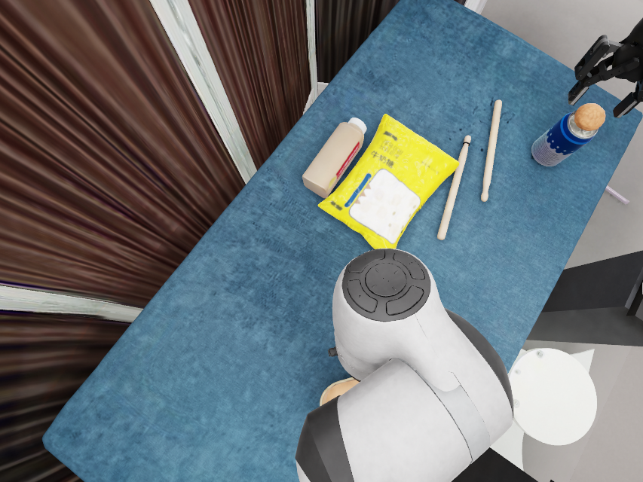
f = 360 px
Work out how far the orange brown ball at pixel <586, 121> is from the camera's viewpoint. -> Approx. 58.5 cm.
How far is the beige drink bottle at pixel <315, 174> from me, looking through this camera? -> Approx. 65.3 cm.
depth from camera for the yellow snack bag at pixel <390, 169> -> Approx. 66.1 cm.
What's the camera's distance to the wooden drumstick at pixel <451, 201>? -> Approx. 68.3 cm.
does point <301, 80> sit closer to the lens than point <90, 22> does -> No.
Which sits in front relative to the camera, point <87, 359> or point <296, 343>? -> Point <296, 343>.
From where the camera stands, is point <509, 93> or point <76, 73> closer? -> Point <76, 73>.
What's the distance from my viewpoint to point <277, 394>? -> Approx. 61.5 cm.
